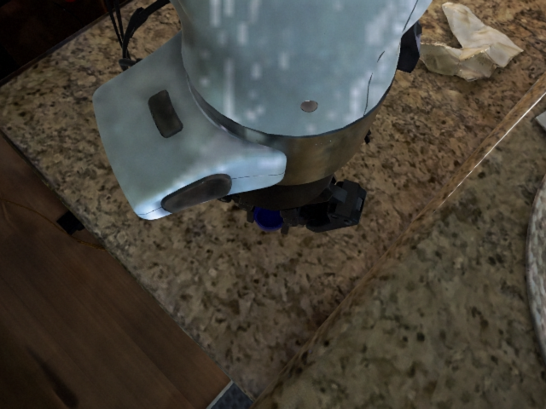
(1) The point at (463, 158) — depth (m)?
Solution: 0.483
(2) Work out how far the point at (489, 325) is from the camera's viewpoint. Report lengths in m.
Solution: 0.301
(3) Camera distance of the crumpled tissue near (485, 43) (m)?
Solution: 0.530
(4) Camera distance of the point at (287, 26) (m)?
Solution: 0.097
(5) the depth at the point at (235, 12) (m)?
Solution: 0.098
